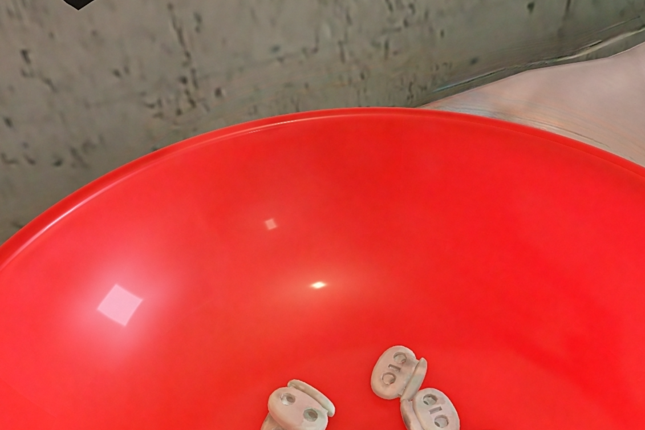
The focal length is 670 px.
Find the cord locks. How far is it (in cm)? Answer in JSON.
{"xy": [297, 411], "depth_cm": 23.7}
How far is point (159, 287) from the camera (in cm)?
25.8
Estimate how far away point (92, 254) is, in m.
0.240
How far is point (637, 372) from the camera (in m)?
0.238
